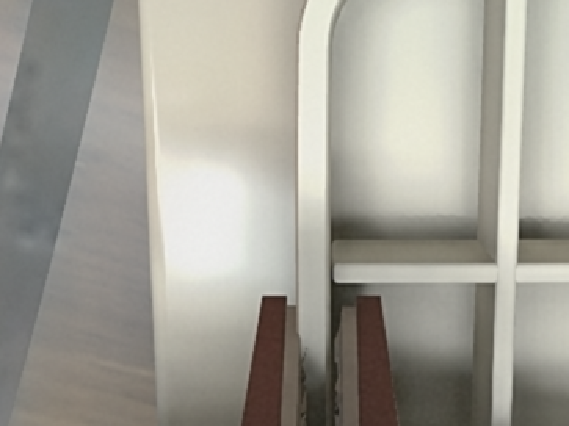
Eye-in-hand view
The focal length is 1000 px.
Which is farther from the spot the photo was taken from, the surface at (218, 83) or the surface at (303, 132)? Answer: surface at (218, 83)
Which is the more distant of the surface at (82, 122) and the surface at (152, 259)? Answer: surface at (82, 122)
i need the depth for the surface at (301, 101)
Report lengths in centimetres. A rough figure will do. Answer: 13
